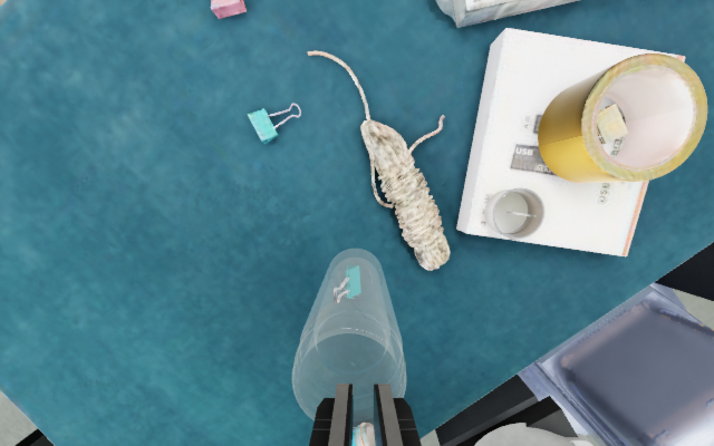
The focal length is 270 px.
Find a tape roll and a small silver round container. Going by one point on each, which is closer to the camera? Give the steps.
Tape roll: at (566, 131), depth ≈ 23.7 cm
Small silver round container: at (513, 217), depth ≈ 27.9 cm
Depths: 23.7 < 27.9
Closer: tape roll
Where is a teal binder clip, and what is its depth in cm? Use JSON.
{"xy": [268, 131], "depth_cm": 29.9}
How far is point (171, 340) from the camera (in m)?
0.340
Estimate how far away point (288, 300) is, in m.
0.332
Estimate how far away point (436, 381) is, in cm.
34.3
